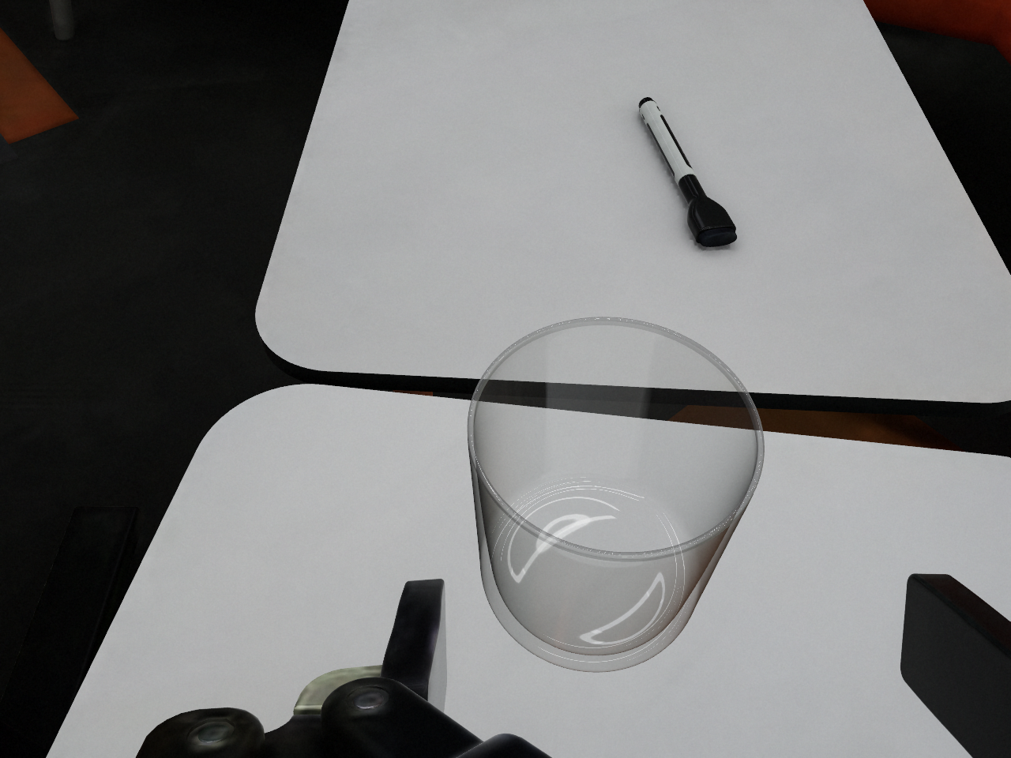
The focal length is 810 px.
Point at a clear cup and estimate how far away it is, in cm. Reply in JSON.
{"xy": [607, 529], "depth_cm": 29.9}
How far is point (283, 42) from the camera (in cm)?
175.7
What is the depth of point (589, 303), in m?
0.377
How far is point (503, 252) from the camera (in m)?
0.399
